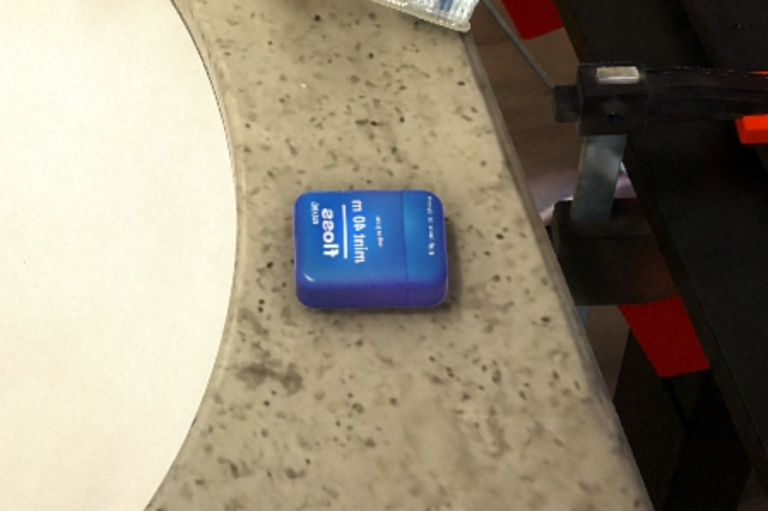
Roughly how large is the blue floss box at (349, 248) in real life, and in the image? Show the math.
Real span ≈ 5.2 cm
Edges: (294, 250), (446, 247)
Span in pixels = √((446 - 294)² + (250 - 247)²) = 152 px
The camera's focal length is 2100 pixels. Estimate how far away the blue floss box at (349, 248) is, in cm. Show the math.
Distance = focal length × real span / span in pixels = 2100 × 5.2 / 152 = 71.8 cm
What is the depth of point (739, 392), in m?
0.77
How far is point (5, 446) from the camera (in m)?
0.82
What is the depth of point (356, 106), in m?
0.77
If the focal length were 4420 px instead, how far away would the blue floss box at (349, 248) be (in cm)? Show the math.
Distance = focal length × real span / span in pixels = 4420 × 5.2 / 152 = 151.2 cm
